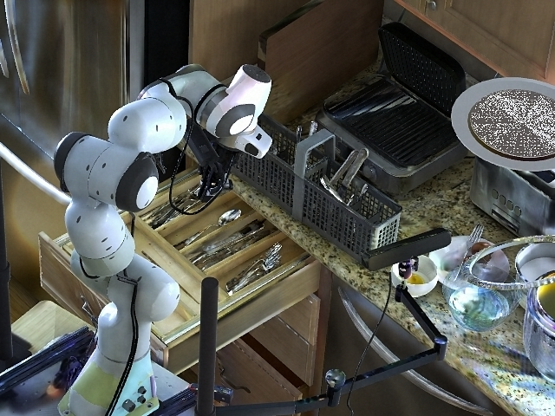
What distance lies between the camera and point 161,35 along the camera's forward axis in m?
4.519

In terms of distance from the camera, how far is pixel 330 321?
460.9 centimetres

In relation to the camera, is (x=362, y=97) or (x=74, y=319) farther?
(x=362, y=97)

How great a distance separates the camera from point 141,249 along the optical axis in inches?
180.63

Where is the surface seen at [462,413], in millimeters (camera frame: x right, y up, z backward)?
(420, -467, -4336)

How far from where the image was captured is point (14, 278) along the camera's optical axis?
5.614m

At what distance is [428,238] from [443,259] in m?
0.438

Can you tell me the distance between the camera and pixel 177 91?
3.958 metres

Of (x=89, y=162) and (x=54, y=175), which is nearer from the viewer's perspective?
(x=89, y=162)

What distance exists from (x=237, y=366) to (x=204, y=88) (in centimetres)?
121.0

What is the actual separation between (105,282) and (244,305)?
60.1 cm

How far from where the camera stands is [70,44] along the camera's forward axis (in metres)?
4.643

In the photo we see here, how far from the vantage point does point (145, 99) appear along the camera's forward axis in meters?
3.757

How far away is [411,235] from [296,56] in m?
0.529

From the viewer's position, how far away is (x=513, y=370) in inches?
165.53

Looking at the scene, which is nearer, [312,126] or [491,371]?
[491,371]

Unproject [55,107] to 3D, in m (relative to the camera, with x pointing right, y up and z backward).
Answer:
(-0.561, 0.254, -4.847)

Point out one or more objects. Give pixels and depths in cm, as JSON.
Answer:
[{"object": "gray plastic basket", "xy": [302, 196], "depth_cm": 446.0}]
